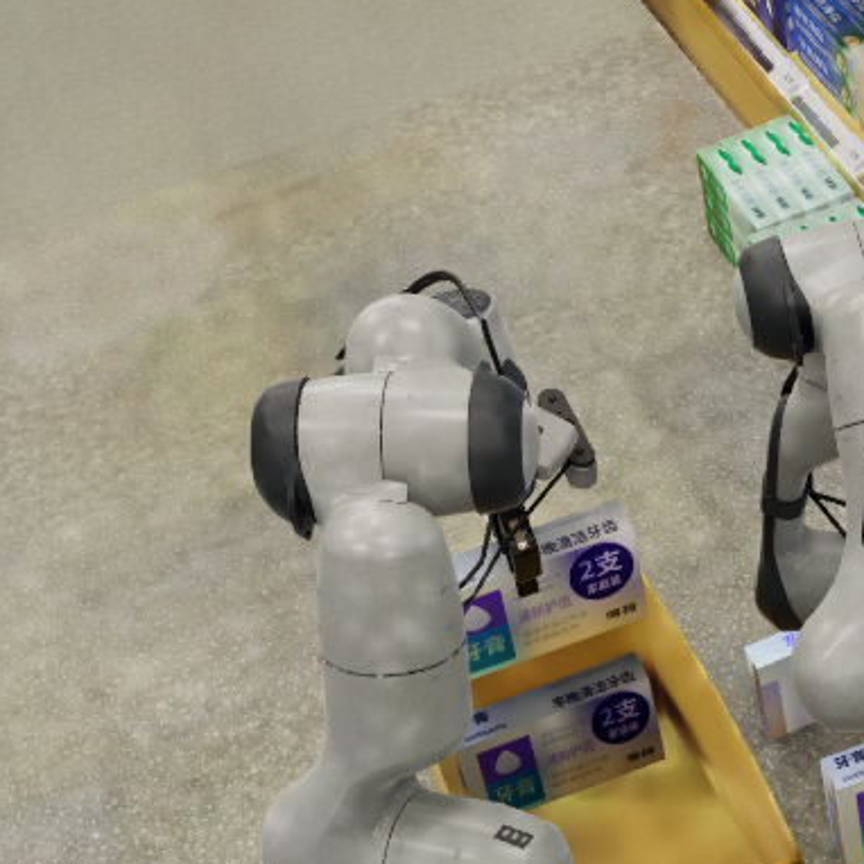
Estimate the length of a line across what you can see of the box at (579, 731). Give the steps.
Physical size ~ 23.2 cm
Edges: (459, 776), (653, 704)
Size in pixels = sqrt((653 - 459)**2 + (776 - 704)**2) = 207 px
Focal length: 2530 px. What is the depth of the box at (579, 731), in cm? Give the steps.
Distance = focal length * physical size / size in pixels = 2530 * 23.2 / 207 = 283.6 cm
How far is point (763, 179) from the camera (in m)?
3.502
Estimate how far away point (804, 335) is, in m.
2.103
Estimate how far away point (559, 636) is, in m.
2.615
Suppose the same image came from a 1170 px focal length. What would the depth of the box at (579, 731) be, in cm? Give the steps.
Distance = focal length * physical size / size in pixels = 1170 * 23.2 / 207 = 131.1 cm
